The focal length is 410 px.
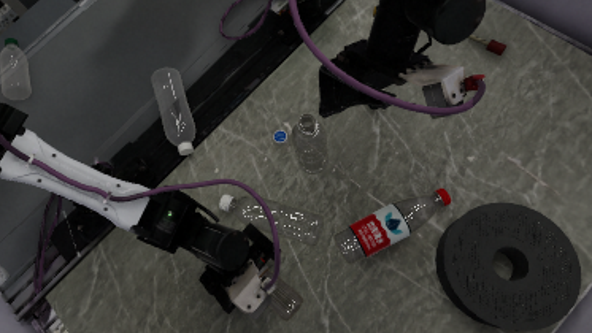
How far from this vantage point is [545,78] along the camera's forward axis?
0.857 metres

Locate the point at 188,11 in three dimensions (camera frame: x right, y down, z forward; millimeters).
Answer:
(-271, -388, 1008)

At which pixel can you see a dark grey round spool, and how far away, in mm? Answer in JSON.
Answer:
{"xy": [530, 246], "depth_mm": 701}

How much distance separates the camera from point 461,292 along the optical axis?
68.9 centimetres

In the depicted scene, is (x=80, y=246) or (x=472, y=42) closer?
(x=80, y=246)

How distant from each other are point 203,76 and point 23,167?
1.737 feet

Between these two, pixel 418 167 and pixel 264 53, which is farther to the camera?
pixel 264 53

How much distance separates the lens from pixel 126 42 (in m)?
1.004

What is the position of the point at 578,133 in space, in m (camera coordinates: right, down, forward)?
(0.525, -0.062, 0.817)

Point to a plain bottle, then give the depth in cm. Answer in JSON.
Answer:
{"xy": [181, 129], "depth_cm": 83.5}

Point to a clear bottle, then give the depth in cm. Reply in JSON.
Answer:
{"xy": [303, 135], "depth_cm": 68.8}

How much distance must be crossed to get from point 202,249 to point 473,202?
1.697ft

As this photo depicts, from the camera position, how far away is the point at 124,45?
1001 millimetres

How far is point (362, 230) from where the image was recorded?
2.420ft

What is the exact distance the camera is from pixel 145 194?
53.5 centimetres

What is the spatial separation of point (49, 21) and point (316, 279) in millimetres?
971

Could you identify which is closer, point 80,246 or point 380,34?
point 380,34

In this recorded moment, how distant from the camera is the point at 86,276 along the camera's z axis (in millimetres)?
822

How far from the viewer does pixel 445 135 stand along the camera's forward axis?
84.1 centimetres

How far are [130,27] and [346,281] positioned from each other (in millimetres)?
801

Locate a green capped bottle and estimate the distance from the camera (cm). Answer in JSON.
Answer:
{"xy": [13, 62], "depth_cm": 95.7}
